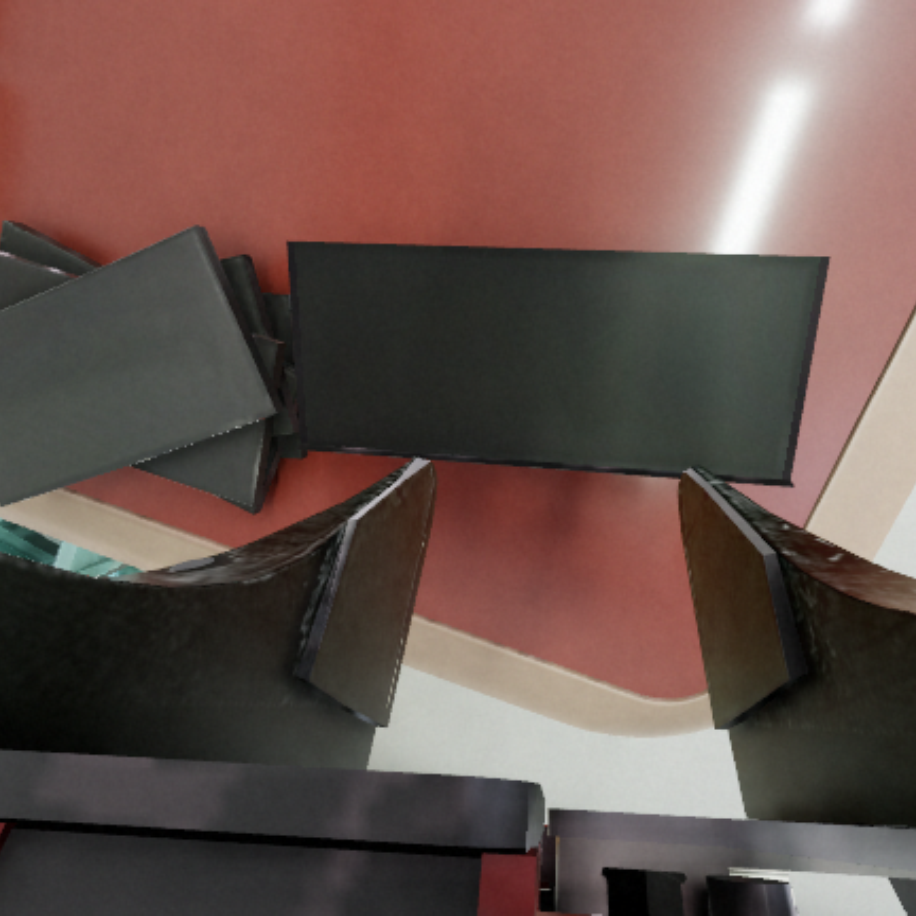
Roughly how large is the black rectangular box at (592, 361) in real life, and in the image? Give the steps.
Actual size ≈ 17.6 cm
Edges: (295, 347), (809, 372)
Apparent size = √((809 - 295)² + (372 - 347)²) = 515 px
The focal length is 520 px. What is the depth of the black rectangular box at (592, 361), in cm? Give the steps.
Depth = focal length × actual size / apparent size = 520 × 17.6 / 515 = 17.8 cm
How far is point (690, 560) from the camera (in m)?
0.14
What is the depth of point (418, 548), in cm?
13.6
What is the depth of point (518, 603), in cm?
30.2
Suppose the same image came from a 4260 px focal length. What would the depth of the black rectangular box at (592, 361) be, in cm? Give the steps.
Depth = focal length × actual size / apparent size = 4260 × 17.6 / 515 = 145.6 cm
